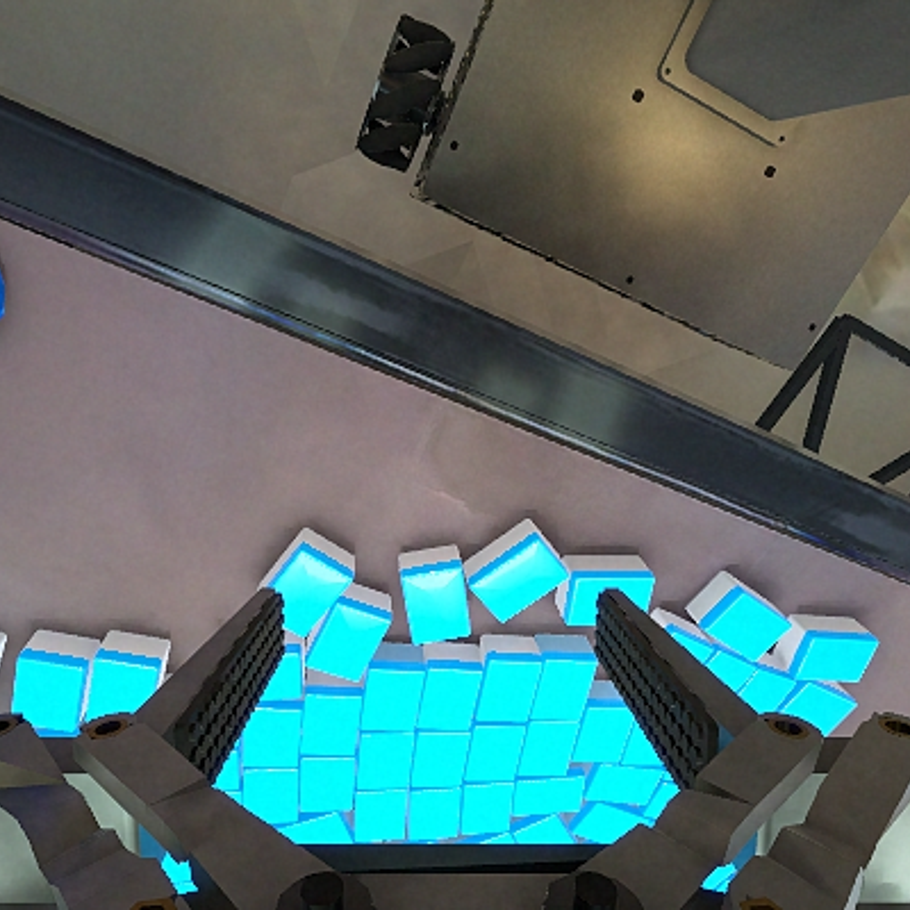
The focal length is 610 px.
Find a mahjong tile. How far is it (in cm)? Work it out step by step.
Pixel: (754, 617)
Edges: (705, 587), (771, 647)
Size in pixels = sqrt((771 - 705)^2 + (647 - 587)^2) = 89 px
Actual size: about 5.7 cm
Depth = focal length * actual size / size in pixels = 610 * 5.7 / 89 = 39.1 cm
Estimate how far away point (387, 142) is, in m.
0.798
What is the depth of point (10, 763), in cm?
9.2
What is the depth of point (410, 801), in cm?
41.8
